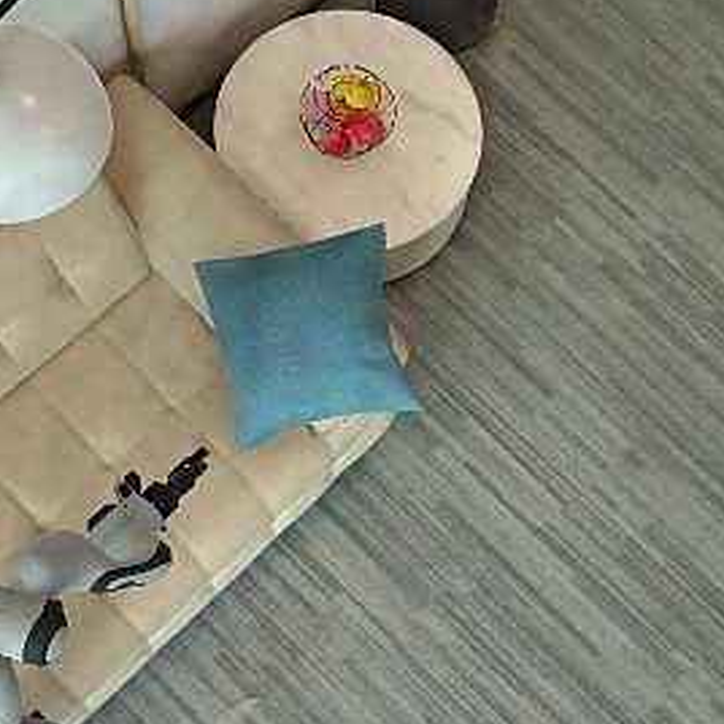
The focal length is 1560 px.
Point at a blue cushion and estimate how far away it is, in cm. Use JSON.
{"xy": [282, 347], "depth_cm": 335.6}
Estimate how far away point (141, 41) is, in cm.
371.5
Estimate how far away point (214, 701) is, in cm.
374.5
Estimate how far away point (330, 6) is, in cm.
435.7
